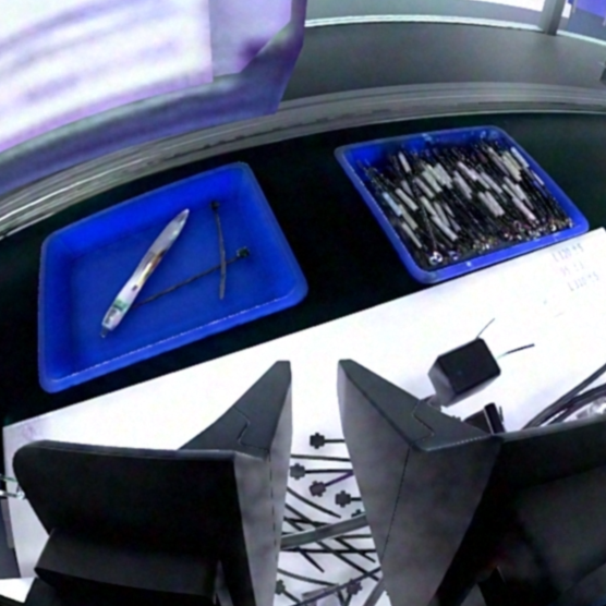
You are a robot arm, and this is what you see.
the black cable @ 577,402 depth: 170 mm
the blue tray @ 87,276 depth: 331 mm
the point at 165,216 depth: 360 mm
the point at 92,282 depth: 326 mm
the point at 215,496 depth: 35 mm
the point at 69,359 depth: 280 mm
sensor-to-point at 268,423 distance: 66 mm
the point at 380,470 camera range: 71 mm
